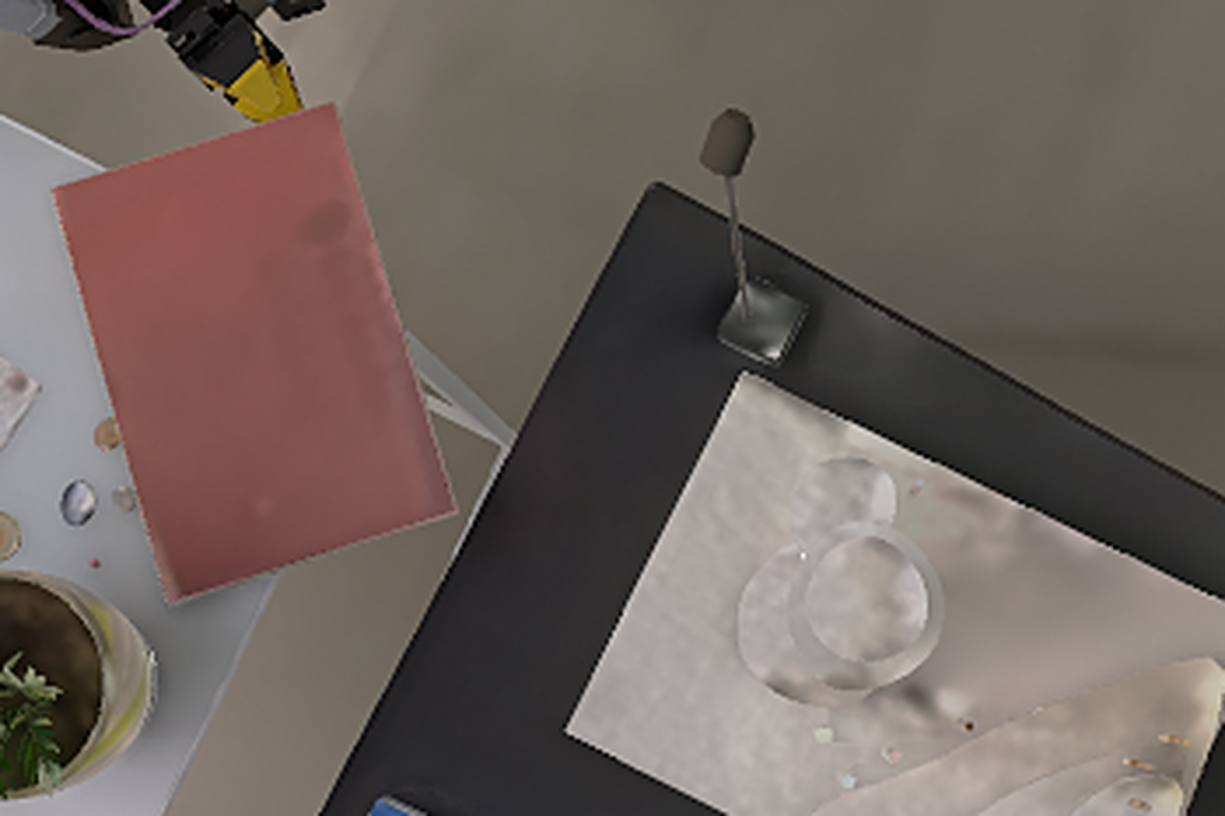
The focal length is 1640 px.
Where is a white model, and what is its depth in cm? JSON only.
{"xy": [971, 744], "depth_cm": 133.2}
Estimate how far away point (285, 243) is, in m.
1.405
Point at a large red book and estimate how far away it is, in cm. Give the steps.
Pixel: (267, 229)
Edge pixels: (189, 146), (314, 560)
Span in pixels = sqrt((314 - 189)^2 + (560 - 146)^2) = 432 px
Actual span: about 37.3 cm
Distance = focal length * actual span / span in pixels = 1640 * 37.3 / 432 = 141.6 cm
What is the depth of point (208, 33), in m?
1.356
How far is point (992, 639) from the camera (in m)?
1.354
